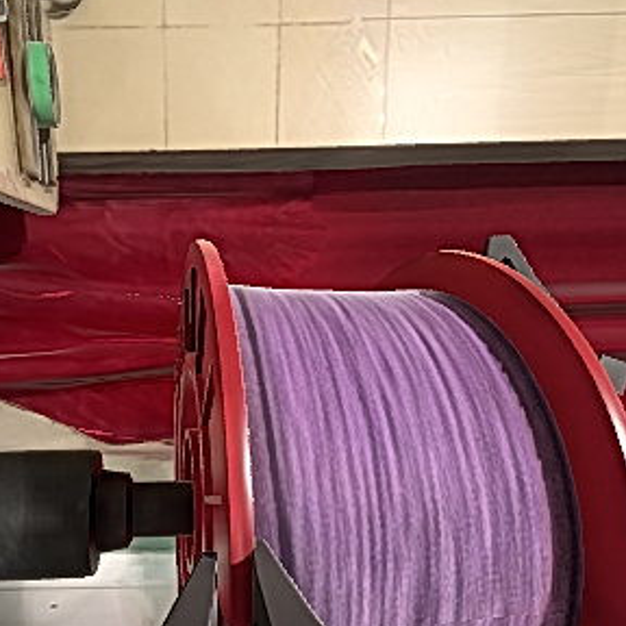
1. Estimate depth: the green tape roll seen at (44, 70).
approx. 51.9 cm
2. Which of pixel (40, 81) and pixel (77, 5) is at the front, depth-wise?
pixel (40, 81)
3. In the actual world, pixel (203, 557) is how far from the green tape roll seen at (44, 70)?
approx. 59.6 cm
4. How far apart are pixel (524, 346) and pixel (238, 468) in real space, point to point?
approx. 10.1 cm
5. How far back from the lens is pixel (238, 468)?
approx. 9.4 cm
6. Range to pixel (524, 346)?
approx. 15.7 cm
